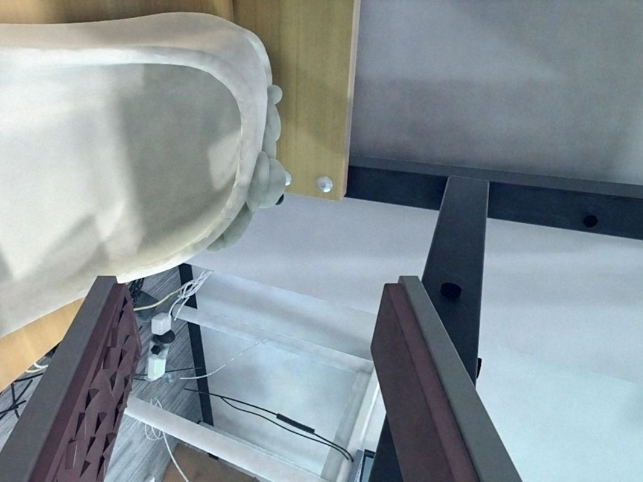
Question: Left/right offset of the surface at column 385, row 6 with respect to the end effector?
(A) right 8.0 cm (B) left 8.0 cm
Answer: A

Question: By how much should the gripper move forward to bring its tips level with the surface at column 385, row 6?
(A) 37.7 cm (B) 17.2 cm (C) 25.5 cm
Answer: C

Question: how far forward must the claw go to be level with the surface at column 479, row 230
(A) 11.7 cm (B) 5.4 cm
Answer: A

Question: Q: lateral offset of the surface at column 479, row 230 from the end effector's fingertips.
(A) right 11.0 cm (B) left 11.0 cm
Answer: A

